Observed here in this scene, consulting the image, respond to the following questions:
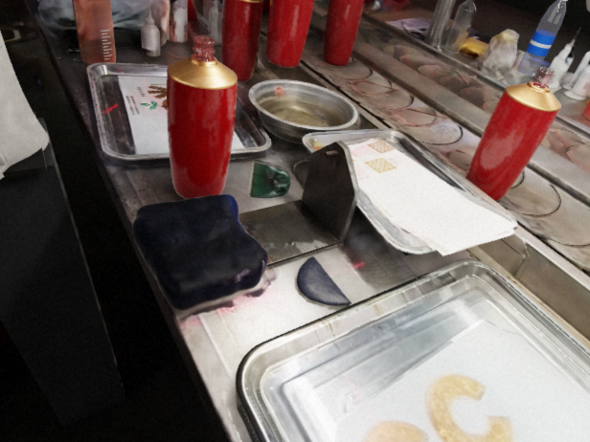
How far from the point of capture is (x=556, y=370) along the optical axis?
435 mm

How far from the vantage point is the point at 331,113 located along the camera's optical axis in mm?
810

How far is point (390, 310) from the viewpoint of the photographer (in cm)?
46.2

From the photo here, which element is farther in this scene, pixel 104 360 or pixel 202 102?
pixel 104 360

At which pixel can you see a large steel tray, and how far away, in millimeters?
[283, 389], 370 millimeters

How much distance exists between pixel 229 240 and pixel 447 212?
0.300 m

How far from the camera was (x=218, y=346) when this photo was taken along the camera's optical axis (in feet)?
1.297

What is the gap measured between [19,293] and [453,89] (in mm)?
1025

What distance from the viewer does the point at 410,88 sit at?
94.5 cm

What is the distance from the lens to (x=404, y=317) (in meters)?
0.460

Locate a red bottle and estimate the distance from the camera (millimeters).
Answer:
(286, 11), 721 millimeters

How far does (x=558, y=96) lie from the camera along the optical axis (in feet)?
3.736

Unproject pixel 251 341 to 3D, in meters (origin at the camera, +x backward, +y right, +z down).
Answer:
(-0.406, -0.043, 0.120)

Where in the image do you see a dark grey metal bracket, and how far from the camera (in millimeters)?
[317,209], 562 millimeters

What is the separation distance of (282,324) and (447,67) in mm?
1007

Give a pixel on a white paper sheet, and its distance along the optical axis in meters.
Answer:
[401, 196], 0.566 meters

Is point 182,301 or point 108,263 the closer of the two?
point 182,301

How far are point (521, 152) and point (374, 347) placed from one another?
1.202 feet

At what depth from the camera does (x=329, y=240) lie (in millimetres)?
533

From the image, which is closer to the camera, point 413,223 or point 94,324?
point 413,223

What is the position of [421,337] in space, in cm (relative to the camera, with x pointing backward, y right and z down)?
(-44.0, 14.3, 13.0)
